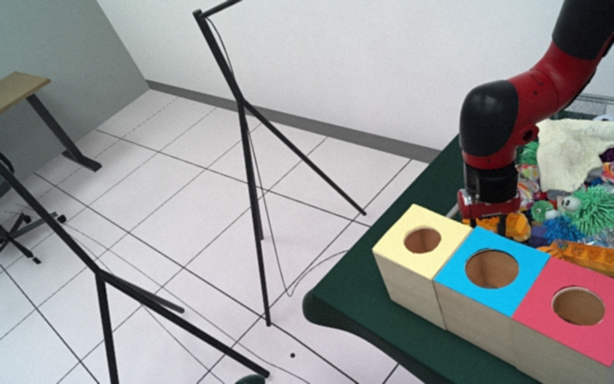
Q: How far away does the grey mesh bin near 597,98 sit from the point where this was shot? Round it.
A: 109 cm
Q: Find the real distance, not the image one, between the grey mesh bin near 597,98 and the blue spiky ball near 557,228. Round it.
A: 41 cm
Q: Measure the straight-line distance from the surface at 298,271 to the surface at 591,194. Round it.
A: 144 cm
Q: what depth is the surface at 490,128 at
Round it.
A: 74 cm
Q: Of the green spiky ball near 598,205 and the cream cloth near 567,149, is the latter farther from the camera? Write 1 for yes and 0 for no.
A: 1
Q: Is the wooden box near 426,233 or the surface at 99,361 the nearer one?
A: The wooden box near 426,233
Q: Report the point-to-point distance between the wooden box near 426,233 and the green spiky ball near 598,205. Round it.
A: 30 cm
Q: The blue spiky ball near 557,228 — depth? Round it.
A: 87 cm
